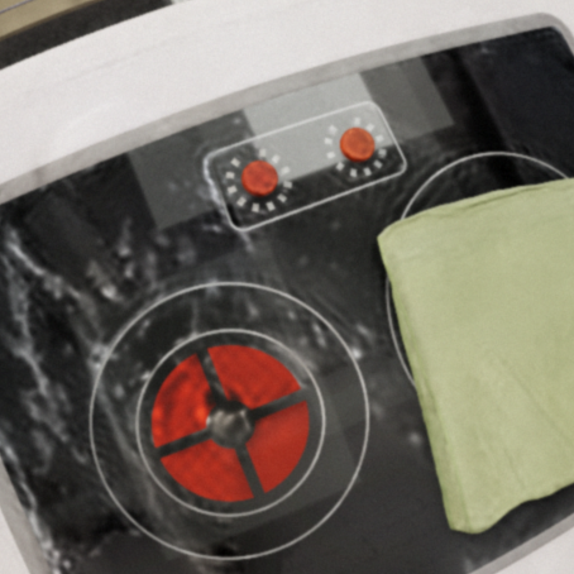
How far away does the green towel @ <482, 319> sit from the point where this was shot? In cm, please. Round it.
=> 20 cm
Quick one: depth of the spot at <151, 315>? In cm, please. Round it.
=> 19 cm
Q: distance between the spot at <151, 315> and the green towel @ <482, 319>? In cm, please. Round it.
=> 11 cm
Tell me the distance from the camera to the spot at <488, 392>. In cm, please. Round it.
=> 20 cm
Using depth, how far is the spot at <488, 392> from the spot at <396, 420>? In cm, please. Round it.
=> 3 cm
Checking: how far is the spot at <396, 420> from my camera right now? In cm, please. Round it.
=> 20 cm
Find the depth of the spot at <292, 171>. In cm, please. Round it.
=> 20 cm
What's the depth to the spot at <301, 564>? In cm, please. Round it.
=> 19 cm
